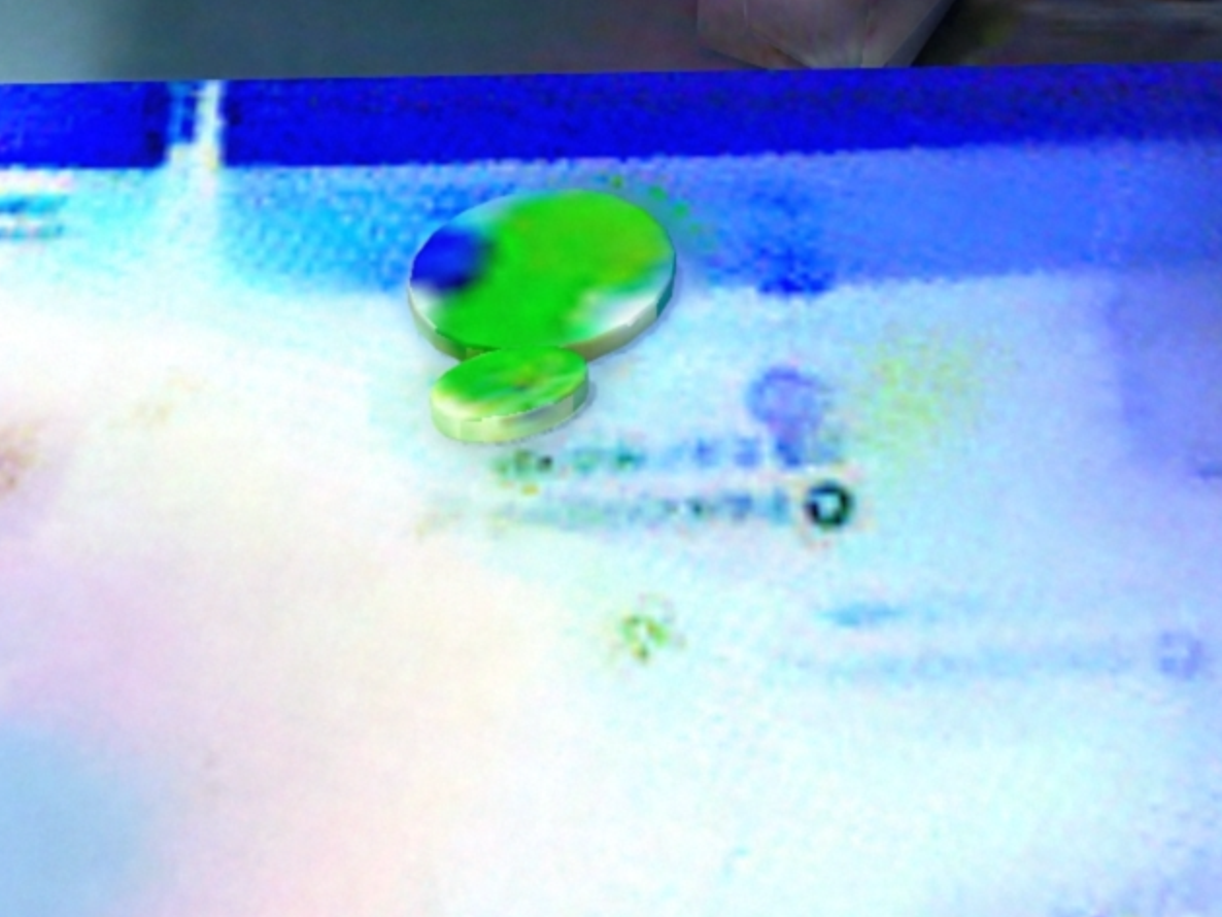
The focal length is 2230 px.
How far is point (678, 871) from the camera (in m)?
0.385
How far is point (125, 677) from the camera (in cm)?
40.0
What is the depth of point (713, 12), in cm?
66.9
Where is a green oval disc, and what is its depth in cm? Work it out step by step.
Position in the image: (581, 253)
Edge pixels: (423, 334), (674, 284)
Span in pixels = √((674 - 423)² + (334 - 284)²) = 256 px
True span ≈ 5.1 cm
Depth = focal length · true span / span in pixels = 2230 · 5.1 / 256 = 44.4 cm
